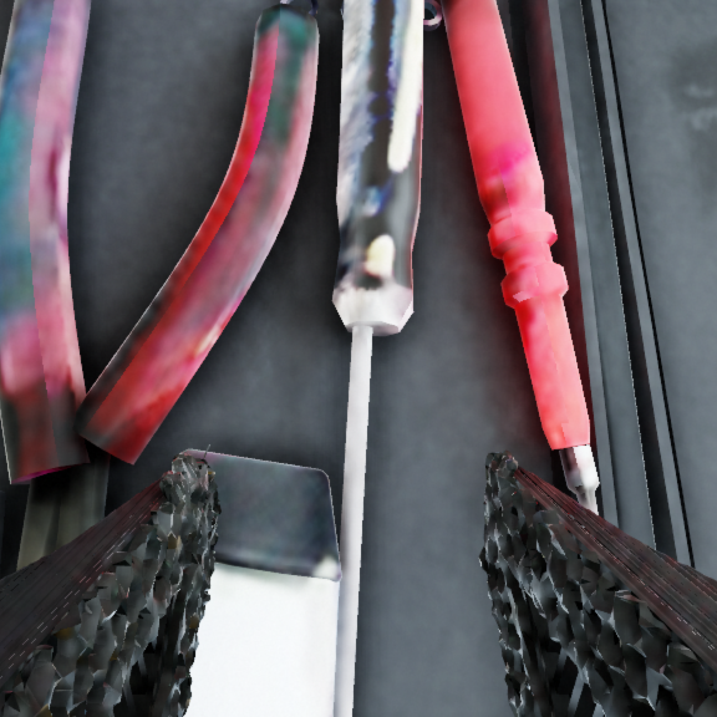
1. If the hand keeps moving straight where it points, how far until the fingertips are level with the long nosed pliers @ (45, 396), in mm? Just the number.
22
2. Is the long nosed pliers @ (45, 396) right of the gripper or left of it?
left
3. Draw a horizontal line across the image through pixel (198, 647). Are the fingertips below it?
No
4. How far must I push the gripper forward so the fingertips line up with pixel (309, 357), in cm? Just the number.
4.9
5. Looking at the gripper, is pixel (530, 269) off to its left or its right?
right
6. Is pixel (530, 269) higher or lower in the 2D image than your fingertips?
Higher
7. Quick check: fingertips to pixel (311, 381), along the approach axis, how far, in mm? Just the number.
46
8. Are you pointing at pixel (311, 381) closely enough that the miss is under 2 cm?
Yes
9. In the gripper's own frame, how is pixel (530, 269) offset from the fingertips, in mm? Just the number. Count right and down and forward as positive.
(43, -19, 55)
